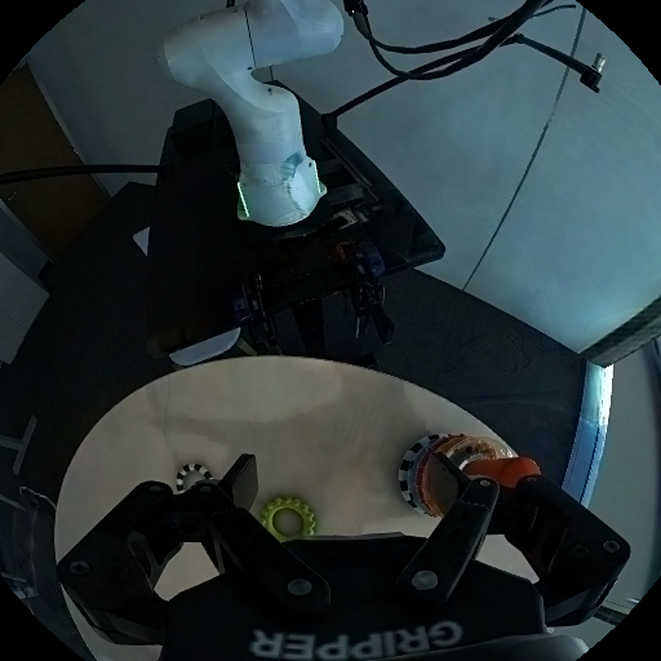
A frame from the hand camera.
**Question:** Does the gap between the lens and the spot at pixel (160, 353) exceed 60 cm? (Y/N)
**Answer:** N

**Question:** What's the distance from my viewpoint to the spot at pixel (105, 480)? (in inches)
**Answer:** approx. 12 in

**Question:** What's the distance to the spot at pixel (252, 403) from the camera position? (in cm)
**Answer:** approx. 37 cm

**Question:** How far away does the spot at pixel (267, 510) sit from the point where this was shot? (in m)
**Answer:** approx. 0.30 m

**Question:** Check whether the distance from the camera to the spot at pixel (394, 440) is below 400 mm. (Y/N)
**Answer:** Y

